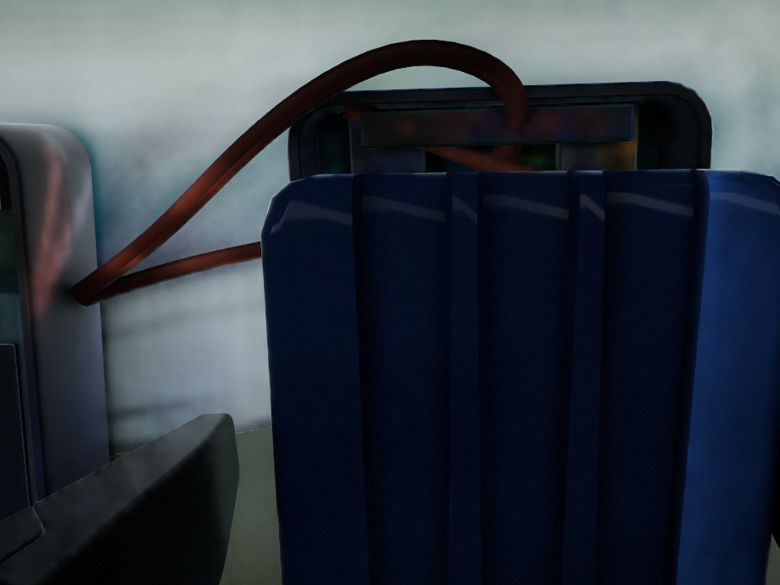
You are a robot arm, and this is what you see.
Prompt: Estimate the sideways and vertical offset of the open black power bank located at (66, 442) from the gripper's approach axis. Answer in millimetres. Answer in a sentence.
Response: To line the gripper up with the open black power bank located at (66, 442) in its own frame, it should move 72 millimetres to the left and 17 millimetres down.

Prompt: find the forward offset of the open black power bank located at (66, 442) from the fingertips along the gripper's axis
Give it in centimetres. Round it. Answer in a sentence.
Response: Depth-wise, along the approach, the open black power bank located at (66, 442) lies in front of the fingers by 3 centimetres.

